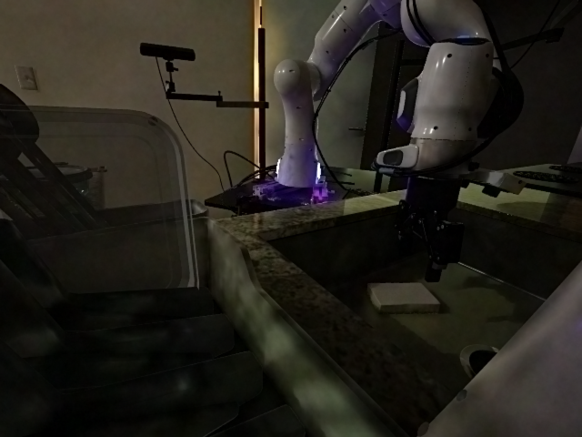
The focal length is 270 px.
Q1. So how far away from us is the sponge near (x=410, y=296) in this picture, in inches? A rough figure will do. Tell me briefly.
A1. Somewhere near 20 inches.

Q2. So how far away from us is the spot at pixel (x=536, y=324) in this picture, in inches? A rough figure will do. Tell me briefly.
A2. Somewhere near 3 inches.

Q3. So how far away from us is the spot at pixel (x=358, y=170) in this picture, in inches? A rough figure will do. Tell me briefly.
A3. Somewhere near 66 inches.

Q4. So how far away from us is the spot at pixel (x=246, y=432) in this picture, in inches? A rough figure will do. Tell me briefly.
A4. Somewhere near 4 inches.

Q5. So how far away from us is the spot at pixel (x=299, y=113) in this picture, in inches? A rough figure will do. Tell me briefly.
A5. Somewhere near 34 inches.

